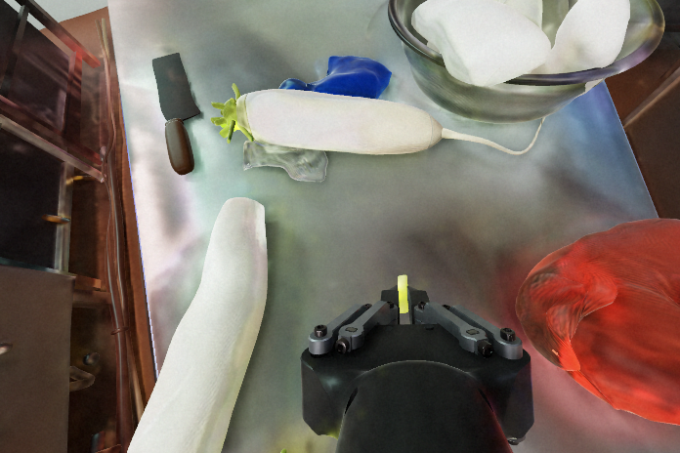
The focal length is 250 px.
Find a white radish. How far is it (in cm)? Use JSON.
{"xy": [351, 119], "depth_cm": 29.6}
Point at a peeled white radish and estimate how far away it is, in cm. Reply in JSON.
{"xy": [233, 289], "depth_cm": 22.8}
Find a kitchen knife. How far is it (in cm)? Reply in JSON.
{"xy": [181, 102], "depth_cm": 41.7}
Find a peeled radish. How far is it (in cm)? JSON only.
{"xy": [501, 48], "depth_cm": 20.3}
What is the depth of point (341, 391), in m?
0.088
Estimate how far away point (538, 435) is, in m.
0.203
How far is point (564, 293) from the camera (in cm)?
19.1
